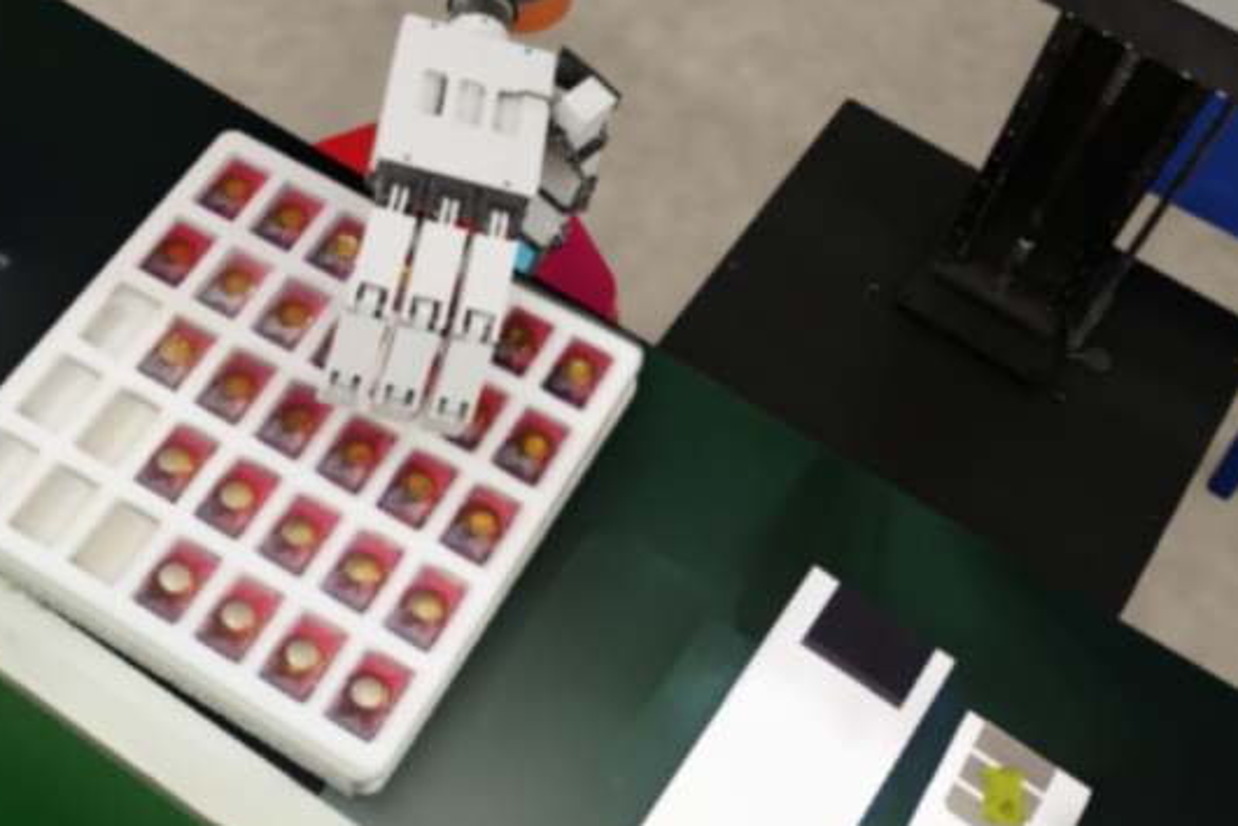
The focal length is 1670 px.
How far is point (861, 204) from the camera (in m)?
1.819
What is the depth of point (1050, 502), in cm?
164.1
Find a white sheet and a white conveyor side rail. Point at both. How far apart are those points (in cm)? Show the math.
White sheet: at (810, 743), depth: about 110.2 cm
White conveyor side rail: at (31, 635), depth: about 110.5 cm
Gap across the image: about 52.0 cm
Depth gap = 110.5 - 110.2 = 0.3 cm
Straight-line distance = sqrt(gap across the image^2 + depth gap^2) = sqrt(52.0^2 + 0.3^2) = 52.0 cm
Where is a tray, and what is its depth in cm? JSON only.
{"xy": [479, 633], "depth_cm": 112.0}
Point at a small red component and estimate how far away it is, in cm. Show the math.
Location: (185, 579)
Opposite edges: (152, 613), (198, 550)
Size in the image = sqrt((198 - 152)^2 + (613 - 550)^2) = 78 px
Physical size: about 5.0 cm
Depth = focal length * physical size / size in the image = 1670 * 5.0 / 78 = 107.1 cm
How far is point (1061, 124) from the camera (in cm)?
153.4
